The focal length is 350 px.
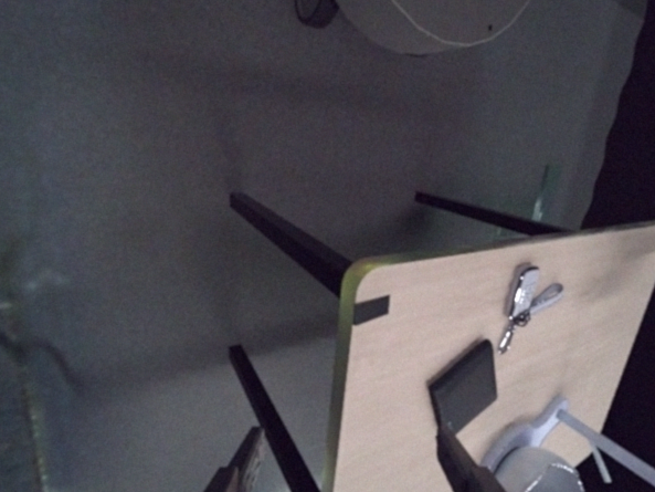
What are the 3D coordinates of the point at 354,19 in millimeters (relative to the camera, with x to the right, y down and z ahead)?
(53, -453, 682)

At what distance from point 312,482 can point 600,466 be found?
48.4 centimetres

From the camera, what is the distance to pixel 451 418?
43.4 cm

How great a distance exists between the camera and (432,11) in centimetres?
61.9

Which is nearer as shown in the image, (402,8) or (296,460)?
(402,8)

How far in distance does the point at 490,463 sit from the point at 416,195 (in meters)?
0.83

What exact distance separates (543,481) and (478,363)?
1.129 ft

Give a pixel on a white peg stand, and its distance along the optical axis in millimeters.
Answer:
(517,438), 569 millimeters

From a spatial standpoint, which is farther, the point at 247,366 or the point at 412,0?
the point at 247,366

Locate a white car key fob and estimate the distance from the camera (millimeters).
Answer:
[528, 281], 432 millimeters

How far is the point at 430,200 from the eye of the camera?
3.754 feet

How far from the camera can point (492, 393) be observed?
468 mm

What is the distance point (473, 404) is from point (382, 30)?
66.9 cm

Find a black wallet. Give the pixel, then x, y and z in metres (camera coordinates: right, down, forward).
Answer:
(461, 393), at (0.161, 0.176, 0.426)

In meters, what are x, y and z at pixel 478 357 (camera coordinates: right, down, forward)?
(0.182, 0.134, 0.422)

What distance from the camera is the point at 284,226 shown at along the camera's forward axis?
25.07 inches

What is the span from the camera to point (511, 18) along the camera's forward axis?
718mm

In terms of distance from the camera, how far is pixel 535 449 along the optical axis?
0.54m

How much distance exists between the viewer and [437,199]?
3.658 ft

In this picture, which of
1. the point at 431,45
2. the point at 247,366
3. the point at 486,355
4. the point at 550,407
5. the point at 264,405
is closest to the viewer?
the point at 486,355
